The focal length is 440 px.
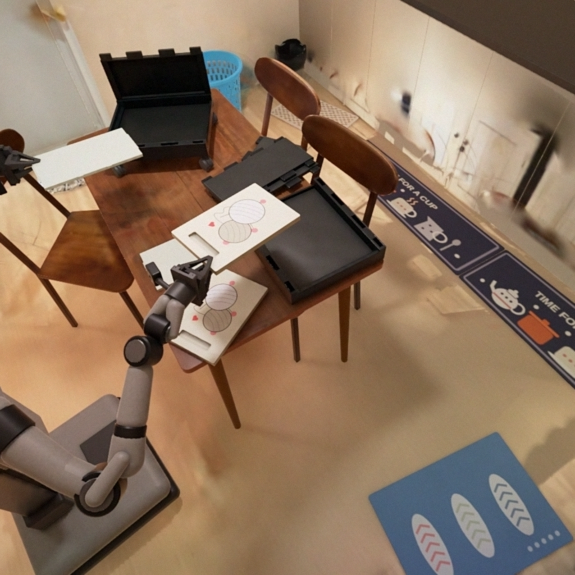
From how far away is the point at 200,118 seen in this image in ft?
5.471

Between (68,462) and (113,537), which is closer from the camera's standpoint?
(68,462)

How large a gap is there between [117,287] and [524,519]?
1.720 meters

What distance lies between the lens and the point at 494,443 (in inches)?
67.42

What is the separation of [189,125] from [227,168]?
0.847 ft

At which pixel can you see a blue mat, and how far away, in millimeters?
(452, 521), 1566 millimeters

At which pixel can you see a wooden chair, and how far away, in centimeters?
(70, 254), 180.8 centimeters

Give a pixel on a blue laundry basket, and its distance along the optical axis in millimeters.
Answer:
(210, 55), 2859 millimeters

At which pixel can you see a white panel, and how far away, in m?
[87,159], 1.286 m

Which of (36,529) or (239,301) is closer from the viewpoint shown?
(239,301)

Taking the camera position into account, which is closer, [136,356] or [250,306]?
[136,356]

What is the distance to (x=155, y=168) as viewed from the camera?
1643mm

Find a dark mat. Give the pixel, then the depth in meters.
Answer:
(494, 277), 2.164 meters

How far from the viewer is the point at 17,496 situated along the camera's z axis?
50.49 inches

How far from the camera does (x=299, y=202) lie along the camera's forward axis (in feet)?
4.807

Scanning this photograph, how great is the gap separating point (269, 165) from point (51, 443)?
1.081 meters

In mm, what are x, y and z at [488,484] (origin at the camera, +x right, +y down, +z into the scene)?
(749, 734, 1629)

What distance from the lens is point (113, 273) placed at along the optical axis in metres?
1.739

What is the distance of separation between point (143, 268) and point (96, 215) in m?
0.741

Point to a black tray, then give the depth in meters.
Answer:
(315,255), 1.328 meters

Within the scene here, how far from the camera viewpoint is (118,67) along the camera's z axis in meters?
1.616

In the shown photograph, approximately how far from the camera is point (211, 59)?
9.431 ft

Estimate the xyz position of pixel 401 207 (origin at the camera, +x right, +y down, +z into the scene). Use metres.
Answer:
(0.644, -0.453, 2.474)
